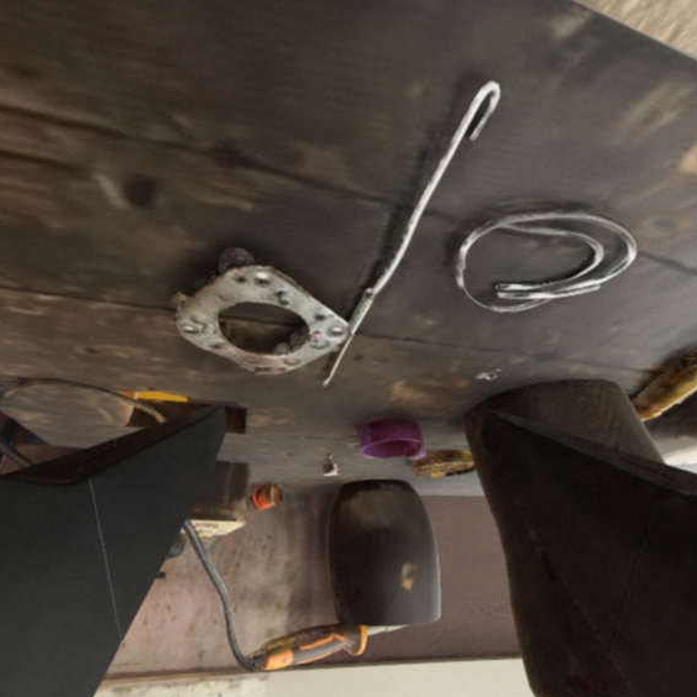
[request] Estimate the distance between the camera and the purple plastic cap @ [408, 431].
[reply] Roughly 24.7 centimeters.
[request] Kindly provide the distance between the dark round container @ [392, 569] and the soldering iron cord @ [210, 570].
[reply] Roughly 20.9 centimeters.
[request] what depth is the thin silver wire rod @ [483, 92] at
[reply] Roughly 7.3 centimeters.
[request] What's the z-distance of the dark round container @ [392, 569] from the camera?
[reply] Roughly 37.4 centimeters.
